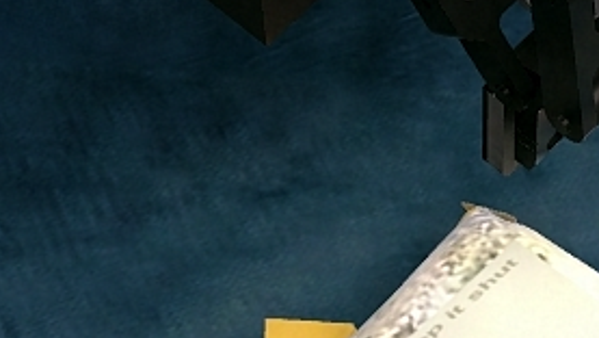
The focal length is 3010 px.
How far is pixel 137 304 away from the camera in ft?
2.98

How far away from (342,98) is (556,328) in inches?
5.28

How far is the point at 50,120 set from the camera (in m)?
0.94

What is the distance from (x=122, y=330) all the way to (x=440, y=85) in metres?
0.13

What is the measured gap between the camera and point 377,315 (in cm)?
85.4

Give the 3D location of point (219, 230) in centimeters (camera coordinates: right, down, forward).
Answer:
(-2.4, 1.9, 92.1)

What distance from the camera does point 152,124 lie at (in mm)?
941

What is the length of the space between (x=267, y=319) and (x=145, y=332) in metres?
0.05

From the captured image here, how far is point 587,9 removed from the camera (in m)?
0.65

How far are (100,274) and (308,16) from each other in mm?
111

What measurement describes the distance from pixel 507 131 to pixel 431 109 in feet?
0.74

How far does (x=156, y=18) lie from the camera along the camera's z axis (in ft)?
3.15

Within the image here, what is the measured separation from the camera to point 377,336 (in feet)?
2.77

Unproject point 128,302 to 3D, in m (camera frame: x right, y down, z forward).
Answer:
(-0.052, 0.040, 0.910)

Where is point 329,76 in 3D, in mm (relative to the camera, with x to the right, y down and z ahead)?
(10, -29, 946)

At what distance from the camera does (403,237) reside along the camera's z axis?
0.92 metres

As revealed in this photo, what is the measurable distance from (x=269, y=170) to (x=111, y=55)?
0.07 metres

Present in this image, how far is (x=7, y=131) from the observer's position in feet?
3.09
